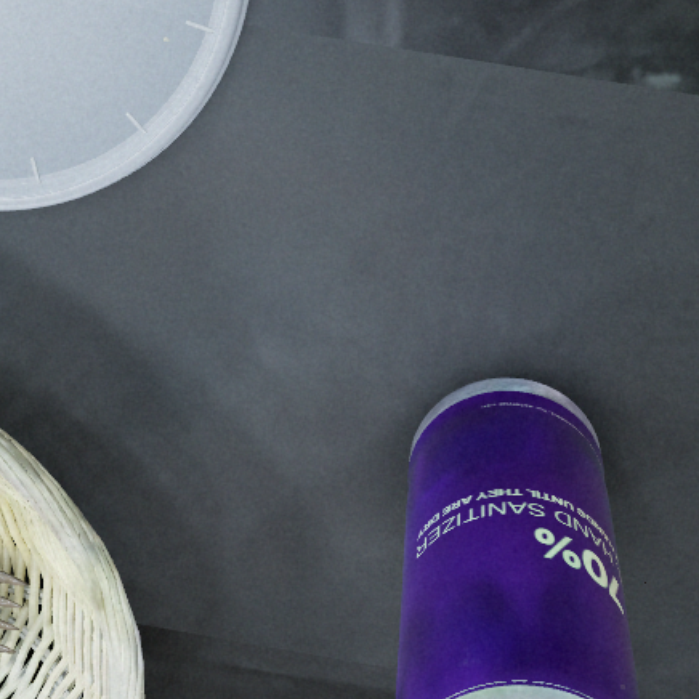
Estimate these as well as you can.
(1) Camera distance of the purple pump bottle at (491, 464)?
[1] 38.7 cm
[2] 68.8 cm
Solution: [1] 38.7 cm
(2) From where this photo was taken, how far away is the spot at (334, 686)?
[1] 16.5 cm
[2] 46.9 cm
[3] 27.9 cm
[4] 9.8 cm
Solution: [2] 46.9 cm
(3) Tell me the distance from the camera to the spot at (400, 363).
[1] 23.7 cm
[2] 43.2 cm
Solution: [2] 43.2 cm
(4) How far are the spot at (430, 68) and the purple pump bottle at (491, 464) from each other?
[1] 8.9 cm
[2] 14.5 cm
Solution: [1] 8.9 cm
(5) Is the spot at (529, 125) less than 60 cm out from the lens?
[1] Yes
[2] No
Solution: [1] Yes
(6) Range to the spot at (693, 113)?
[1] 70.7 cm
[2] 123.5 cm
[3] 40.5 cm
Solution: [3] 40.5 cm
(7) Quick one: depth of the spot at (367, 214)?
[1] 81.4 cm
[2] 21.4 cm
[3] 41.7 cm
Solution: [3] 41.7 cm
